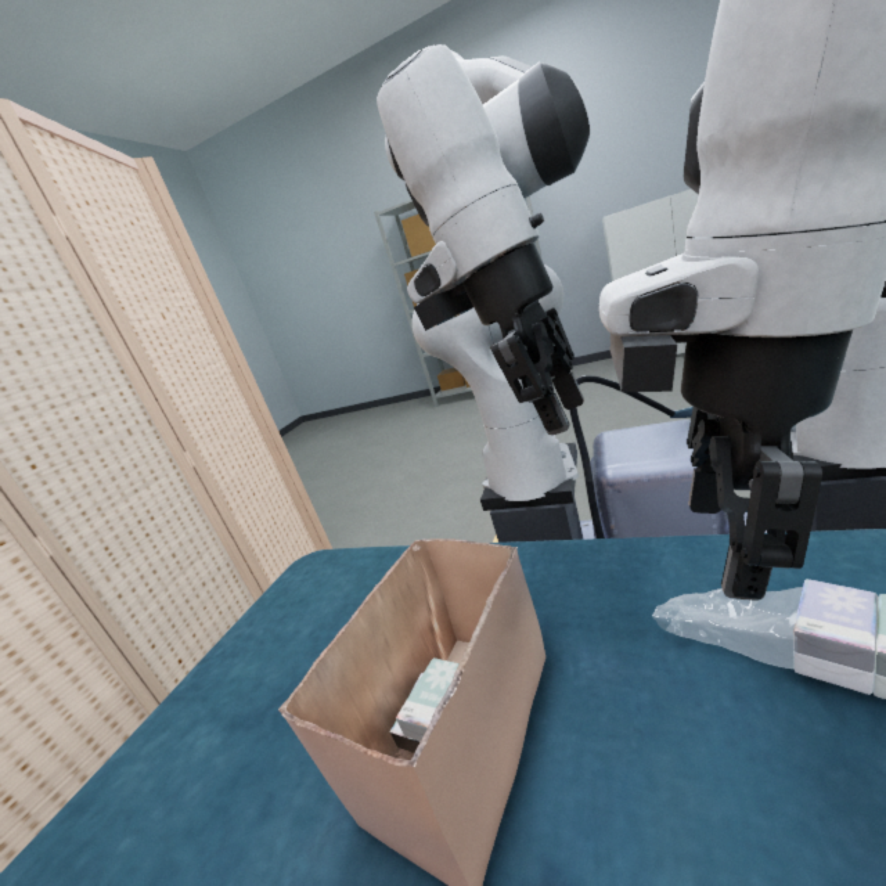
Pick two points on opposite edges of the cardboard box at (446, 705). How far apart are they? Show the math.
Actual size ≈ 21.2 cm
Opposite edges: (313, 665), (525, 729)
Apparent size = √((525 - 313)² + (729 - 665)²) = 221 px
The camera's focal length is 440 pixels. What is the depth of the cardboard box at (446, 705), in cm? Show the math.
Distance from the camera = focal length × actual size / apparent size = 440 × 21.2 / 221 = 42.2 cm
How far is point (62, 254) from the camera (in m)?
0.993
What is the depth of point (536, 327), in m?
0.405
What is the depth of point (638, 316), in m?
0.231
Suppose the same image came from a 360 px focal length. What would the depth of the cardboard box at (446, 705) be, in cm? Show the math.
Distance from the camera = focal length × actual size / apparent size = 360 × 21.2 / 221 = 34.5 cm
